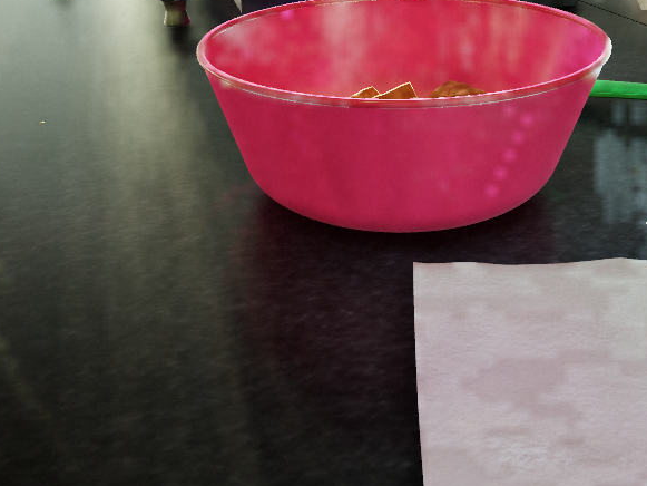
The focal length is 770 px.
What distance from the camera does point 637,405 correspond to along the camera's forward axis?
146 mm

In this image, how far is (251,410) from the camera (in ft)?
0.51

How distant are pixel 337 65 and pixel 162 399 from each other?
6.26 inches

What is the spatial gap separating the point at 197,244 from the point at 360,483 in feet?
0.33

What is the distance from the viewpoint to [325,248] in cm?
21.2

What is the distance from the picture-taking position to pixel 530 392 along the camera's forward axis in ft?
0.49

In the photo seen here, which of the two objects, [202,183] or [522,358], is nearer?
[522,358]

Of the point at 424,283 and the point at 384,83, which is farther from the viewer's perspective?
the point at 384,83

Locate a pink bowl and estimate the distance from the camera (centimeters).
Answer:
[481, 136], 18.4 centimeters

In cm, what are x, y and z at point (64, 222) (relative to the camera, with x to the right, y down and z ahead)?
(-7.8, -0.6, 23.2)

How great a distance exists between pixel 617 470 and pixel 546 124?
9.2 cm

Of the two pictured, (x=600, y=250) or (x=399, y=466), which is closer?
(x=399, y=466)

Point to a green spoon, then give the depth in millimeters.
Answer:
(628, 91), 288 millimeters

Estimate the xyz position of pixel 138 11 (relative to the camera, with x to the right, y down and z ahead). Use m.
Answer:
(-0.114, -0.143, 0.476)

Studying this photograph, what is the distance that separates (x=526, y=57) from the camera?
25.8cm

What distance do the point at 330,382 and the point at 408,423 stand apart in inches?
0.79

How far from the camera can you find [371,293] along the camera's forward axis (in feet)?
0.63

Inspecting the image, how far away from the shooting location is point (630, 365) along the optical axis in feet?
0.51

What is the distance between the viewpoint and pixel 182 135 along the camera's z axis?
0.954ft
